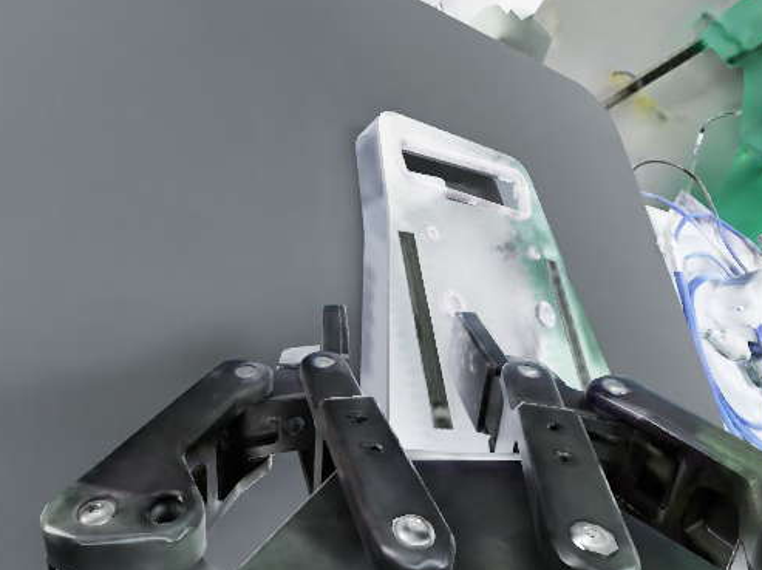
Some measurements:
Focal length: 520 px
Sideways adjustment for the spot at (560, 90)? Roughly is fine. 0.19 metres right
how far ahead of the gripper tips is the spot at (560, 90) along its axis
Roughly is fine. 0.34 metres
On the wrist camera, does the arm need to shift up or down to be pointed dead at the spot at (560, 90)? up
